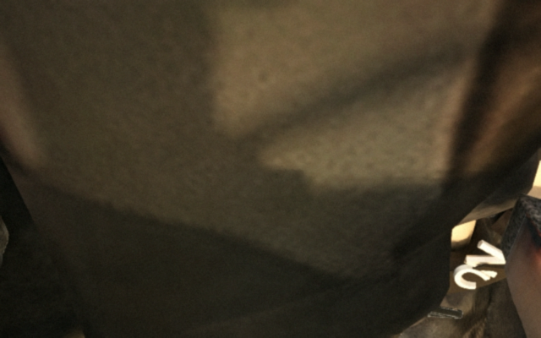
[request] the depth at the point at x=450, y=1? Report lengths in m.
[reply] 0.060 m
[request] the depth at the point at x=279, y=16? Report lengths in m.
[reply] 0.065 m
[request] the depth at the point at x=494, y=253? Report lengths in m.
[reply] 0.273 m
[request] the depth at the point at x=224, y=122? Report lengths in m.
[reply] 0.078 m
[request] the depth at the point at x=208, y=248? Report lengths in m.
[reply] 0.100 m
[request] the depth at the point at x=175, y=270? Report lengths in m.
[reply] 0.106 m
